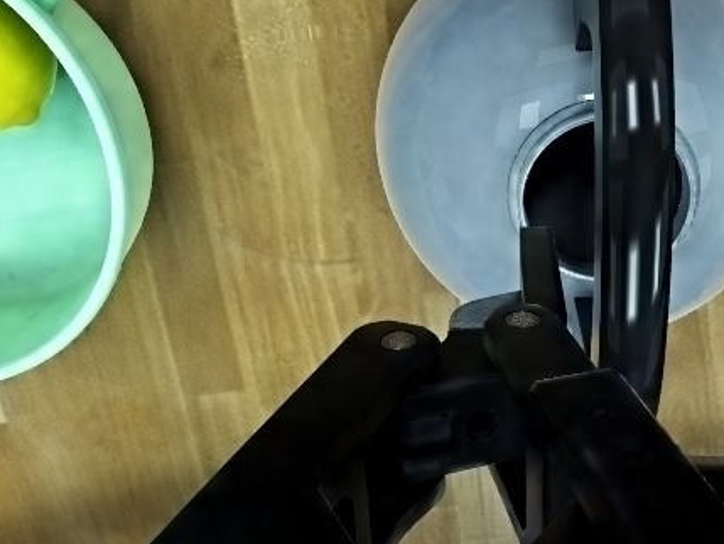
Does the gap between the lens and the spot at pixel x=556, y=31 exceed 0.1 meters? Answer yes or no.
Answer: Yes
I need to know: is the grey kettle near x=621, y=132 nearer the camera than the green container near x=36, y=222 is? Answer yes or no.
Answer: Yes
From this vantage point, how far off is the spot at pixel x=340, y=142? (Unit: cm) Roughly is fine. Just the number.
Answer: 31
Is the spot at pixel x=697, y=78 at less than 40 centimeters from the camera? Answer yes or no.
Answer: Yes
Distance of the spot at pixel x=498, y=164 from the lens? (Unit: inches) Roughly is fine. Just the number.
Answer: 8
